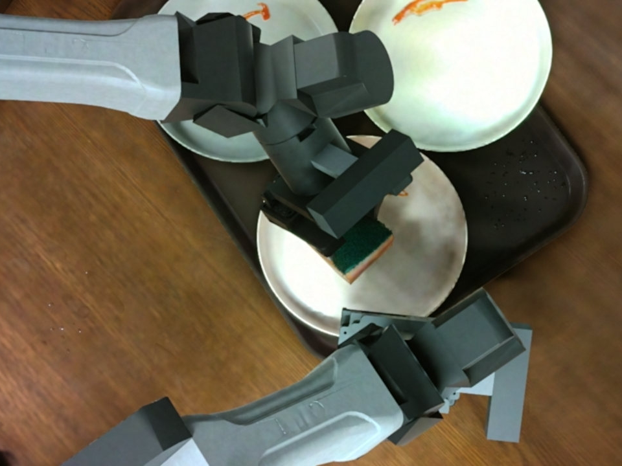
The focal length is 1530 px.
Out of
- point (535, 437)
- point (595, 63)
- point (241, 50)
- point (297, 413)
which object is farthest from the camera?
point (595, 63)

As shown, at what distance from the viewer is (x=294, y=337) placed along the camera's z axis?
135.0 centimetres

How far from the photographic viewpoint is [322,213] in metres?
1.121

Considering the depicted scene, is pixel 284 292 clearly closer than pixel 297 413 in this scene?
No

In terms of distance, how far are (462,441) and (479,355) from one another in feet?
0.827

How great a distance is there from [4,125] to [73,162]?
0.242ft

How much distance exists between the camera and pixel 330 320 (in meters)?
1.346

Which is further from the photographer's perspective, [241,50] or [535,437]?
[535,437]

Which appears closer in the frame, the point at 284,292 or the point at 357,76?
the point at 357,76

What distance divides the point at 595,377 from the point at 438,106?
0.281 meters

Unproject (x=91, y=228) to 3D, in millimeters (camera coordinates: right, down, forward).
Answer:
(-197, -4, 1379)

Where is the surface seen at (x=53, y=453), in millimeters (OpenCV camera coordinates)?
(-223, 191, 1329)

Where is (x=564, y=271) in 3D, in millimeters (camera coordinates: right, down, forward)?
(226, 34, 1360)

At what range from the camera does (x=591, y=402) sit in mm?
1330

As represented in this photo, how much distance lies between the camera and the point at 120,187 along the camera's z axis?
4.554ft

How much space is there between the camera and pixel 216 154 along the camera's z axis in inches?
54.46

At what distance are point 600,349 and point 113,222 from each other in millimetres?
449

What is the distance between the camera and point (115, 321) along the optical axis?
1357mm

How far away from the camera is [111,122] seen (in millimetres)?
1404

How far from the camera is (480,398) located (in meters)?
1.333

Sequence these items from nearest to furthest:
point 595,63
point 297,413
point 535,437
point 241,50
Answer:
point 297,413 < point 241,50 < point 535,437 < point 595,63

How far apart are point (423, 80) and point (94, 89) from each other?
41.4 cm

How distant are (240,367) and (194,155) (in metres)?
0.199
